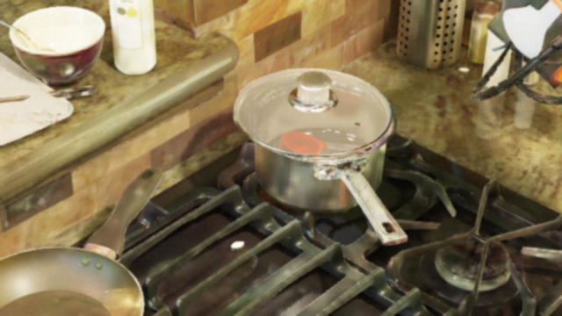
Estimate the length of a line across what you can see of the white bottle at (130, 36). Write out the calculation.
Actual span ≈ 5.1 cm
Edges: (112, 38), (154, 35)
Apparent span = sqrt((154 - 112)^2 + (38 - 35)^2) = 42 px
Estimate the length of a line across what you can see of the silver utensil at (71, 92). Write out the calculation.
Actual span ≈ 5.5 cm
Edges: (51, 95), (97, 89)
Apparent span = sqrt((97 - 51)^2 + (95 - 89)^2) = 46 px
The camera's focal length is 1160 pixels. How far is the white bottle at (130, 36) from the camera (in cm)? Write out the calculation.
Distance from the camera = focal length * actual span / apparent span = 1160 * 5.1 / 42 = 140.9 cm
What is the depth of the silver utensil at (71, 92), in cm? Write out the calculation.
Distance from the camera = focal length * actual span / apparent span = 1160 * 5.5 / 46 = 138.7 cm
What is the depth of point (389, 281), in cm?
134.3
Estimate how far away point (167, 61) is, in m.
1.471
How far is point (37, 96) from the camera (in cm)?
138.0
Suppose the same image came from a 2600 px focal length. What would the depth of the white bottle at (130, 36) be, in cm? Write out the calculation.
Distance from the camera = focal length * actual span / apparent span = 2600 * 5.1 / 42 = 315.7 cm
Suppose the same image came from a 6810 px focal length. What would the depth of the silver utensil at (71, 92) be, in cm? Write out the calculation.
Distance from the camera = focal length * actual span / apparent span = 6810 * 5.5 / 46 = 814.2 cm
